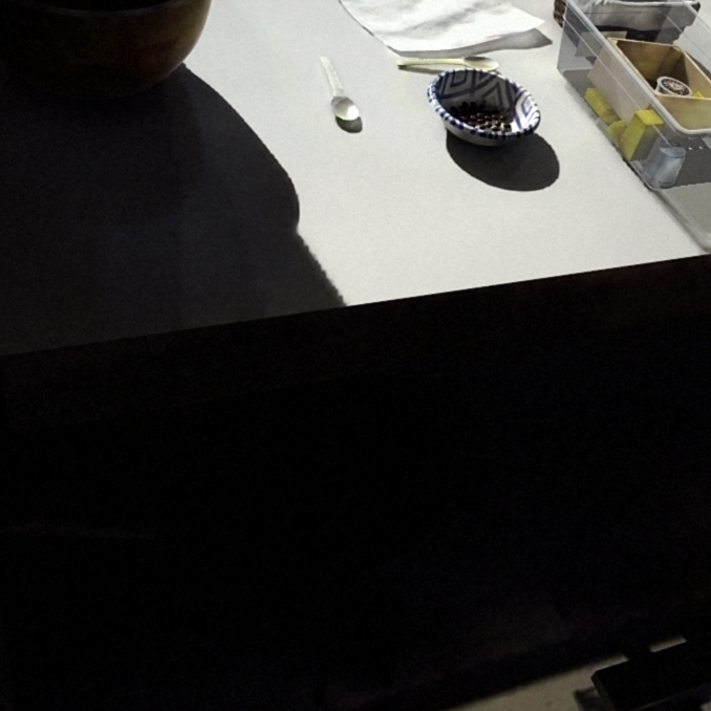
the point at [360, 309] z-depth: 3.3 feet
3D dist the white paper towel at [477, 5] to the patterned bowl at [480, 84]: 0.8 feet
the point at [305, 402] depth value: 4.3 feet
